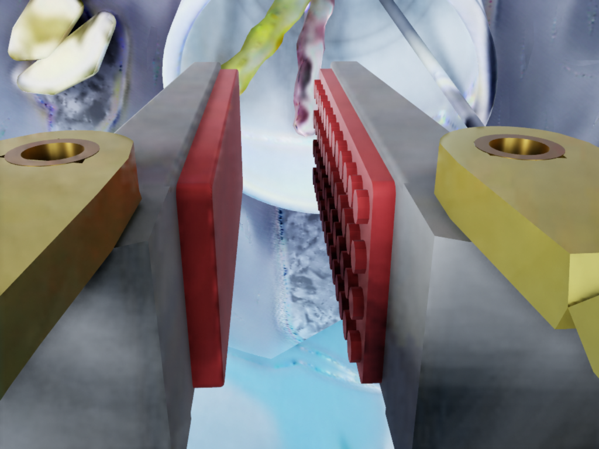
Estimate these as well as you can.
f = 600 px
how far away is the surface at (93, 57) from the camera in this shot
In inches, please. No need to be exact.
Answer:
9 in
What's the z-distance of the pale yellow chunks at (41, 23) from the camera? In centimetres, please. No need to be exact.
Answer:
21 cm
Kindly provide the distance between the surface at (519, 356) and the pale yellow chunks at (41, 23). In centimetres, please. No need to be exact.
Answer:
22 cm
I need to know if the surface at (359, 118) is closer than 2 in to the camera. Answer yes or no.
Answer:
no
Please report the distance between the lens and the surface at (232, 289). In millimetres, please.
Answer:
75 mm
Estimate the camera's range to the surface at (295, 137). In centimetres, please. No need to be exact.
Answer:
19 cm
